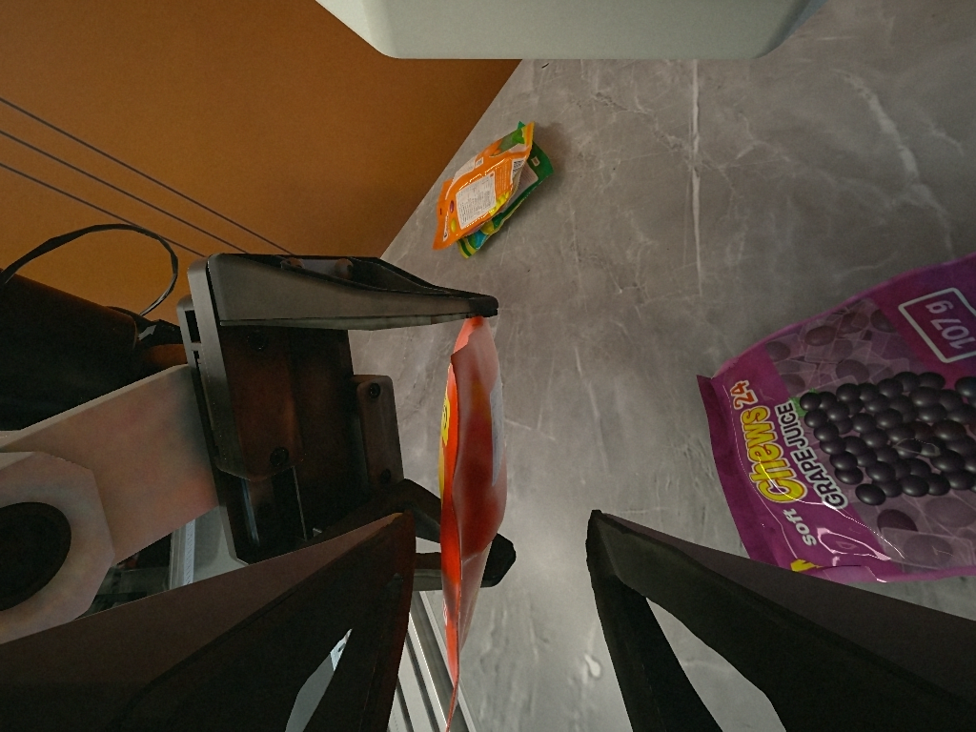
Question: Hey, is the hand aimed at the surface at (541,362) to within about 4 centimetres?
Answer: nope

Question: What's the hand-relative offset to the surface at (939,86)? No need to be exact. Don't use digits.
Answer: thirty centimetres to the right, twenty-one centimetres up and twenty centimetres forward

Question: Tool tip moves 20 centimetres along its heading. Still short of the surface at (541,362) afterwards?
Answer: yep

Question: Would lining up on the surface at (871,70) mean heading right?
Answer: yep

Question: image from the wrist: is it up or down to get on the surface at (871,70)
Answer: up

